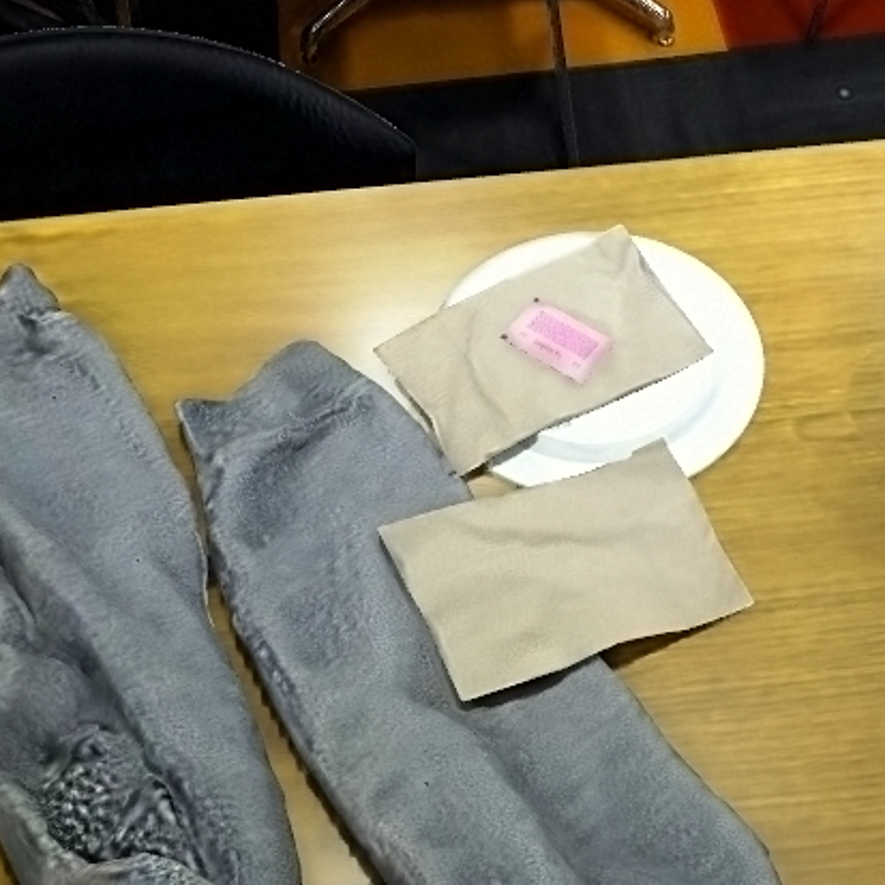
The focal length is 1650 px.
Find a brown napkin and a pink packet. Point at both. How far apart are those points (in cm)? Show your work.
Brown napkin: at (541, 583), depth ≈ 81.8 cm
Pink packet: at (564, 350), depth ≈ 91.3 cm
Gap in the image plane ≈ 11.2 cm
Depth gap = 91.3 − 81.8 = 9.5 cm
Total distance = √(gap in the image plane² + depth gap²) = √(11.2² + 9.5²) = 14.7 cm
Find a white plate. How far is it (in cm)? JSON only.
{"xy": [716, 386], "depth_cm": 90.4}
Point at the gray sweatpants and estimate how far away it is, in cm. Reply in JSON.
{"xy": [451, 796], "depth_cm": 73.5}
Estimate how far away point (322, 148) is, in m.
1.091
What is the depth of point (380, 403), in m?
0.891
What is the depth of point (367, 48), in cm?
226.8
